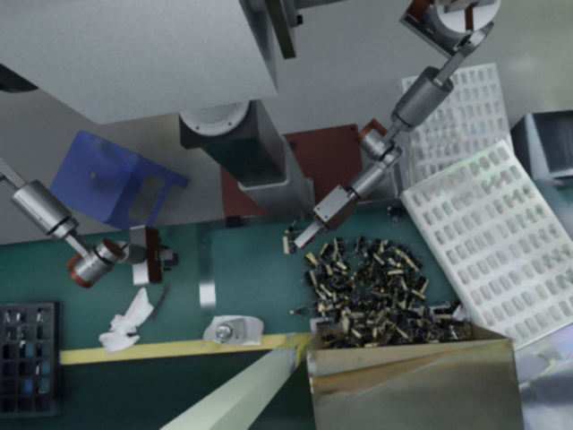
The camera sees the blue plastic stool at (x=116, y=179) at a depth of 1.76 meters.
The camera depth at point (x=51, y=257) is 1.43 meters.
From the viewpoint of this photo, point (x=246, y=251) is 1.32 meters away.
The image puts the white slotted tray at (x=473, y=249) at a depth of 1.19 meters.
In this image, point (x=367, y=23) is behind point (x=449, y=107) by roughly 0.72 meters.
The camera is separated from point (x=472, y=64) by 2.06 meters.
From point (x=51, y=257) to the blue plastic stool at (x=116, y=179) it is 0.44 meters.
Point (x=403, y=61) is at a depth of 2.11 meters.
